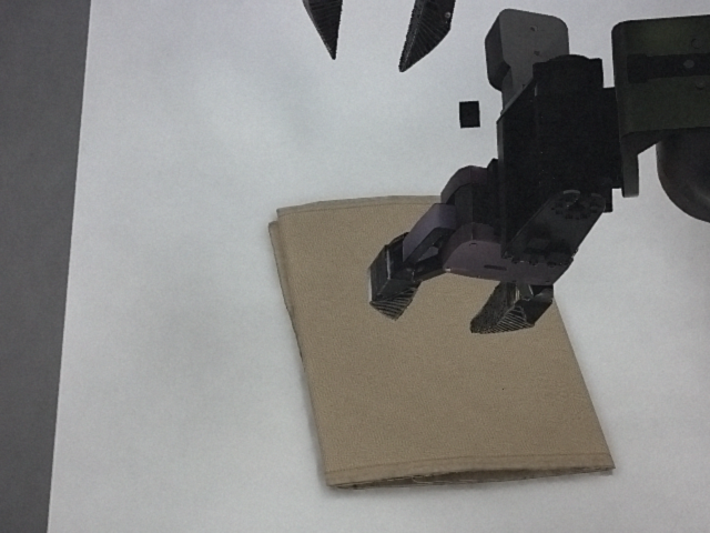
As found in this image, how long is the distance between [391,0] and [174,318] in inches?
20.07

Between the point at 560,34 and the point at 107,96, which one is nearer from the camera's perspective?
the point at 560,34

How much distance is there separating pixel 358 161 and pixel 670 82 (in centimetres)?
72.3

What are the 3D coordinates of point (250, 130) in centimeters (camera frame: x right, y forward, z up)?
(-9.1, 215.6, 11.8)

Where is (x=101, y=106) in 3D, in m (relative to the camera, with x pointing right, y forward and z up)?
(-0.223, 2.180, 0.141)

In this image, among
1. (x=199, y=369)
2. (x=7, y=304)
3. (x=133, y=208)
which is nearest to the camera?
(x=199, y=369)

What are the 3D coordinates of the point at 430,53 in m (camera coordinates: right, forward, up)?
(0.069, 2.259, 0.193)

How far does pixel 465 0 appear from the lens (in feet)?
7.65

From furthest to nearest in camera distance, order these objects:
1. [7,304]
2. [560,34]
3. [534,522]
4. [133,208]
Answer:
1. [7,304]
2. [133,208]
3. [534,522]
4. [560,34]

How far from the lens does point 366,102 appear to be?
7.197 feet

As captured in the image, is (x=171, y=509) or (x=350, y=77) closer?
(x=171, y=509)

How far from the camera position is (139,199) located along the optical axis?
2.07 metres

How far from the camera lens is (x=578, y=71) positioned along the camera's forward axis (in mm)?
1497

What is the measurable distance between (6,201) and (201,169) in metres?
1.33

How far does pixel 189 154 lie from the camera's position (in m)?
2.12

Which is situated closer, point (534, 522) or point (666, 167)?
point (666, 167)

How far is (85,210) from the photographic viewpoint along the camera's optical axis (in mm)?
2059

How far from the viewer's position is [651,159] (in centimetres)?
213.5

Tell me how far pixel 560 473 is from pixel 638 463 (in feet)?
0.20

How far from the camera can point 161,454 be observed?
182.3cm

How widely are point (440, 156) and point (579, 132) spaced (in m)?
0.66

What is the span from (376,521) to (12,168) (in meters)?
1.78

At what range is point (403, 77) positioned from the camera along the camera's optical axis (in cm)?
222.7
